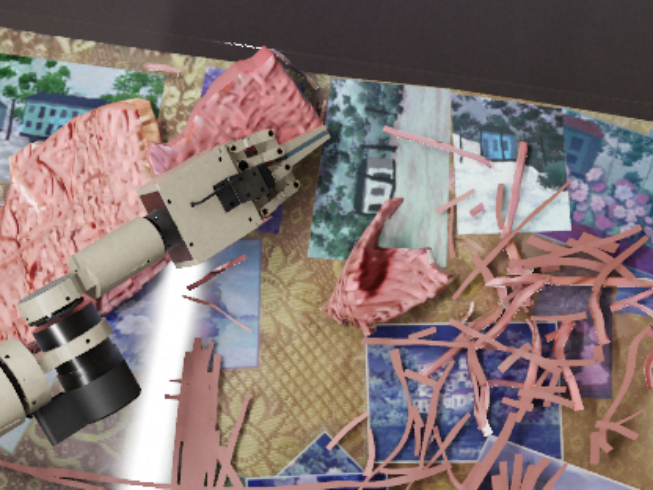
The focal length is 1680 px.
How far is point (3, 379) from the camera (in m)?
1.360
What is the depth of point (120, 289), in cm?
159.8
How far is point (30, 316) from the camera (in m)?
1.398
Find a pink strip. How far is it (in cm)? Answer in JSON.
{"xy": [507, 223], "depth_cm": 159.1}
